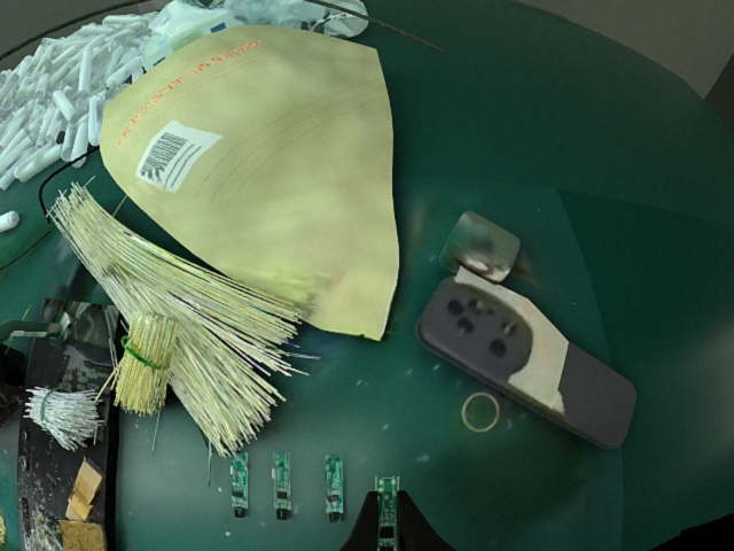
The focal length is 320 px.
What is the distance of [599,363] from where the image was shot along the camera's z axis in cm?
15.9

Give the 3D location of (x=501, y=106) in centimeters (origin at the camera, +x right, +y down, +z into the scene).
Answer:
(14.5, -18.1, 29.3)

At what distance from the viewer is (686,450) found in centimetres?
13.5

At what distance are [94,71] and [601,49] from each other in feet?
3.41

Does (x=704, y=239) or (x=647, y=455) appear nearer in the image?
(x=647, y=455)

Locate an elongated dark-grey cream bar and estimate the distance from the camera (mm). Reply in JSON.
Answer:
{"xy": [595, 405], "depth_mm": 147}

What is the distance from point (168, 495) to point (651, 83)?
1.05 m

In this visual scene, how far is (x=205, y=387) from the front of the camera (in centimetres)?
14.1

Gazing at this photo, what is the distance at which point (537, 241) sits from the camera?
0.21m

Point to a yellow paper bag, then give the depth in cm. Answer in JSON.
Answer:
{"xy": [264, 171], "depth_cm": 17.7}

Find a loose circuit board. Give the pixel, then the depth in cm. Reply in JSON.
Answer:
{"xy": [333, 497], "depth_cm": 13.3}

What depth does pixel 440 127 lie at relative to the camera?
0.866 feet

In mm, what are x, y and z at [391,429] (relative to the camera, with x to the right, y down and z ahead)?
(13, 80, 153)

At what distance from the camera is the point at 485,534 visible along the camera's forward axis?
0.13 meters

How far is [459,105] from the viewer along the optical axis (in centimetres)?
28.5

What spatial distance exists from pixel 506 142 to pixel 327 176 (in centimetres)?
17.7

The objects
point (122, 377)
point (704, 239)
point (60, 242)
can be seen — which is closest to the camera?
point (122, 377)

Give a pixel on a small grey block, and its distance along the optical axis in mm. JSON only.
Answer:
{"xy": [486, 260], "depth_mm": 167}

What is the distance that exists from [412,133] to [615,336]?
9.01 inches

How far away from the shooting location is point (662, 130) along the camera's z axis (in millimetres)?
340
